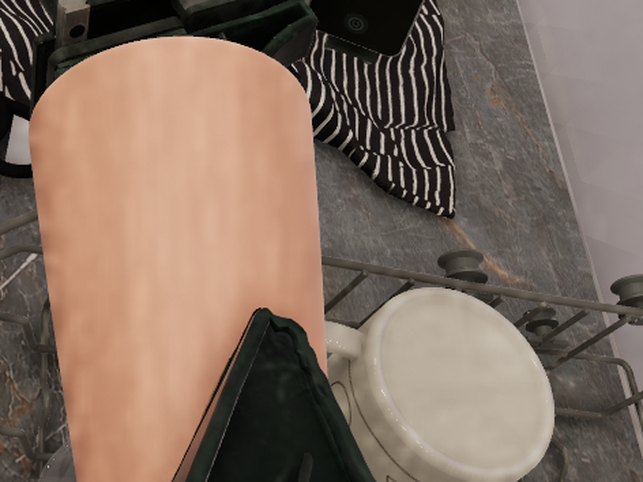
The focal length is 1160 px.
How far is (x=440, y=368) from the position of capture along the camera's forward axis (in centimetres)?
56.2

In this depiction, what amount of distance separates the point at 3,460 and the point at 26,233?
0.131 m

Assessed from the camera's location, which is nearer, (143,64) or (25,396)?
(143,64)

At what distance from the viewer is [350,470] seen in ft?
0.847

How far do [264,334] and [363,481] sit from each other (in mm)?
41

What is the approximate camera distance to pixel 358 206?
30.06 inches

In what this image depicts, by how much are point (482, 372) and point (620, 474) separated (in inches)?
8.94

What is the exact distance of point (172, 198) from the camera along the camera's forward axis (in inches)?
11.75

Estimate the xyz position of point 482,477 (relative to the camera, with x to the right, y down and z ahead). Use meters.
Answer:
(0.072, 0.106, 0.536)

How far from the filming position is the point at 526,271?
31.74 inches

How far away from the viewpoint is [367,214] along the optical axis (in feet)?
2.504

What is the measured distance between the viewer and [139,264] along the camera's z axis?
0.291 m

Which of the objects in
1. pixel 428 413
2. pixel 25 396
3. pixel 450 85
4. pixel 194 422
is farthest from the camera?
pixel 450 85

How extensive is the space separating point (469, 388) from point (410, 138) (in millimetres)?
277

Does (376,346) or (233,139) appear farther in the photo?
(376,346)

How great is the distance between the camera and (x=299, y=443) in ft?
0.848

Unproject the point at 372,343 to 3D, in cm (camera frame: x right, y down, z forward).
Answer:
(2.4, 4.8, 54.9)
